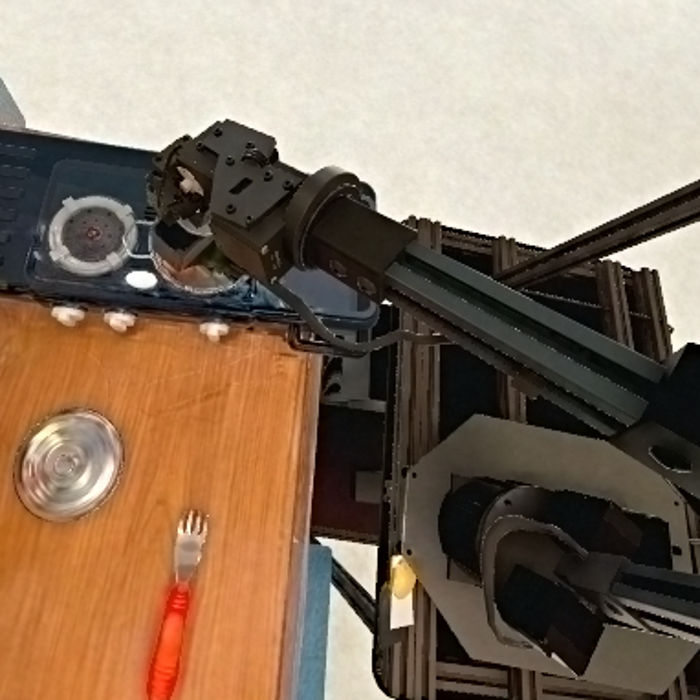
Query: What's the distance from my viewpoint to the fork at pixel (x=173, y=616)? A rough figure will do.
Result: about 38cm
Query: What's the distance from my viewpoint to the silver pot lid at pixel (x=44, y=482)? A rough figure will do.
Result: about 35cm
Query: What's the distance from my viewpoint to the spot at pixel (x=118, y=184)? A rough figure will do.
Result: about 37cm
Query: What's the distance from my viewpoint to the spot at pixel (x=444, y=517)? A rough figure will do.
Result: about 46cm
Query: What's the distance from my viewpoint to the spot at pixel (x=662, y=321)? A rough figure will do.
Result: about 62cm
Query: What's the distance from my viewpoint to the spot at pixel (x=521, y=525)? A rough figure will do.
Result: about 37cm
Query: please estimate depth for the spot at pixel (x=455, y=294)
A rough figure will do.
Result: about 17cm
